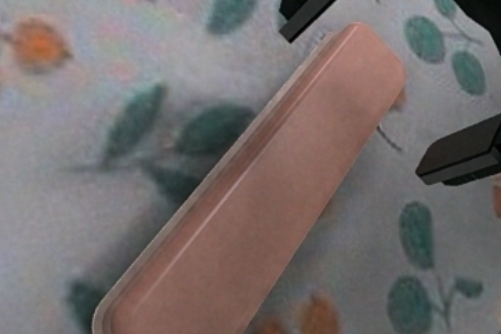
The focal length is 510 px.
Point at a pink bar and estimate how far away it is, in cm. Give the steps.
Pixel: (229, 250)
Opposite edges: (221, 171), (303, 239)
Size in pixels = √((303 − 221)² + (239 − 171)²) = 107 px
Actual size ≈ 4.4 cm
Distance from the camera = focal length × actual size / size in pixels = 510 × 4.4 / 107 = 21.0 cm
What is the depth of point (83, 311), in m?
0.19
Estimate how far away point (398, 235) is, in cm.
26.7
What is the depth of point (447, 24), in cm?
33.2
